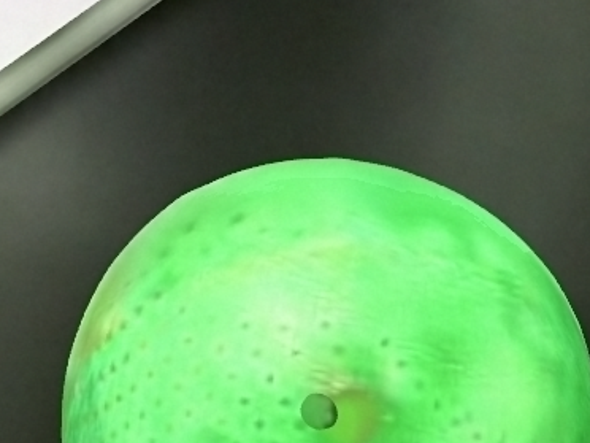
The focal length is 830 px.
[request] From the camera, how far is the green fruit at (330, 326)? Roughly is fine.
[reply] About 9 cm
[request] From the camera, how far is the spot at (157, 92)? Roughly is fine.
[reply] About 18 cm
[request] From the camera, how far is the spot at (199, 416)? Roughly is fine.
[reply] About 9 cm
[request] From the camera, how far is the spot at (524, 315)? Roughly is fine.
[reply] About 9 cm
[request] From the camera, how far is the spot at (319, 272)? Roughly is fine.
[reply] About 9 cm
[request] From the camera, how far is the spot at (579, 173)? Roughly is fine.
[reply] About 17 cm
